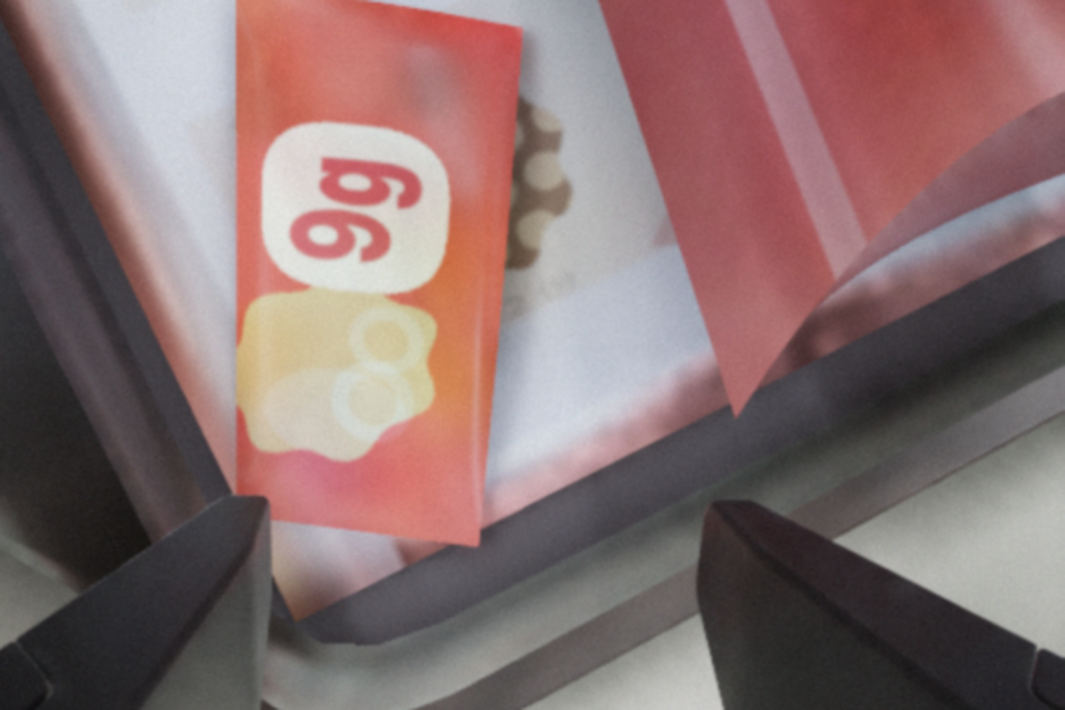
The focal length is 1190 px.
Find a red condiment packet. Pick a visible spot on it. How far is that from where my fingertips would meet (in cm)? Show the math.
Where the fingertips would meet: at (486, 551), depth ≈ 11.1 cm
Red condiment packet: at (398, 97), depth ≈ 18.2 cm
Forward = object depth − fingertip depth = 18.2 − 11.1 = 7.1 cm
Right of the fingertips ≈ -1.0 cm
Down from the fingertips ≈ -5.7 cm
Total distance = √(forward² + right² + down²) = √(7.1² + (-1.0)² + (-5.7)²) = 9.2 cm
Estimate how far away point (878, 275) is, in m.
0.188
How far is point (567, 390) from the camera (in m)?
0.183
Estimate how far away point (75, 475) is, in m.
0.163
